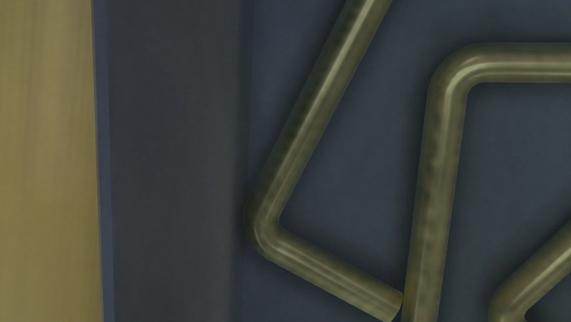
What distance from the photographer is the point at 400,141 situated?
0.345 ft

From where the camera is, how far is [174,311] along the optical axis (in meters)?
0.087

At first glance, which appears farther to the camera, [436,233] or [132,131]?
[436,233]

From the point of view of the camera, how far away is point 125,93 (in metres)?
0.065

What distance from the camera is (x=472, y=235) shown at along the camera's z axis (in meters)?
0.109

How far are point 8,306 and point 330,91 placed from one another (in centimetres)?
6.5

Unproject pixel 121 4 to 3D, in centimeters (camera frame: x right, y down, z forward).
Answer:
(-1.3, -1.3, 6.2)

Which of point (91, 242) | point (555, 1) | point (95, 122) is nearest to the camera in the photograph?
point (95, 122)

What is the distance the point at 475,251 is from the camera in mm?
110

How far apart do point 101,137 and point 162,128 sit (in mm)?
12

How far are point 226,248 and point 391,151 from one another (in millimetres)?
27

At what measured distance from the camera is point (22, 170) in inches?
4.48

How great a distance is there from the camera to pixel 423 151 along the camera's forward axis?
0.102 metres

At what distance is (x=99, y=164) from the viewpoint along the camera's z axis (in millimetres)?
64

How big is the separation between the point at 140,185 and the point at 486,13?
5.3 cm

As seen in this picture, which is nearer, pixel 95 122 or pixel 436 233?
pixel 95 122

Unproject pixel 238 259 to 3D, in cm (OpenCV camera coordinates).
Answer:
(-0.7, 1.5, 11.2)

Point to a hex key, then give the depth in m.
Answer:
(562, 255), 0.104 m
